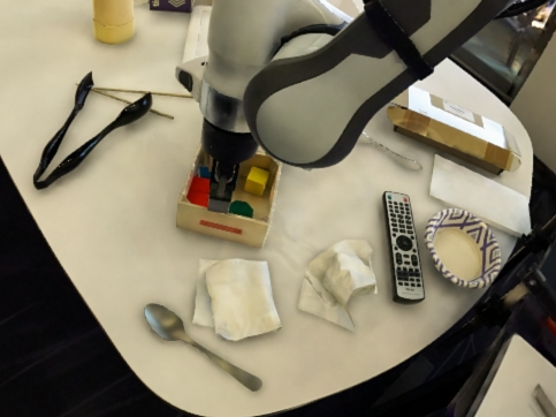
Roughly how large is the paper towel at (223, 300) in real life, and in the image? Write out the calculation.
Real size ~ 10.2 cm
Edges: (195, 300), (272, 300)
Apparent size = 272 - 195 = 77 px
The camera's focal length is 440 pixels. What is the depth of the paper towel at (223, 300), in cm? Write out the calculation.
Distance = focal length * real size / apparent size = 440 * 10.2 / 77 = 58.3 cm
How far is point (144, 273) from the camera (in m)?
0.585
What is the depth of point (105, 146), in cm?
73.2
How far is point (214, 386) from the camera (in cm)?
49.0
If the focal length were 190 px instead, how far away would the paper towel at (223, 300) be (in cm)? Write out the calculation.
Distance = focal length * real size / apparent size = 190 * 10.2 / 77 = 25.2 cm
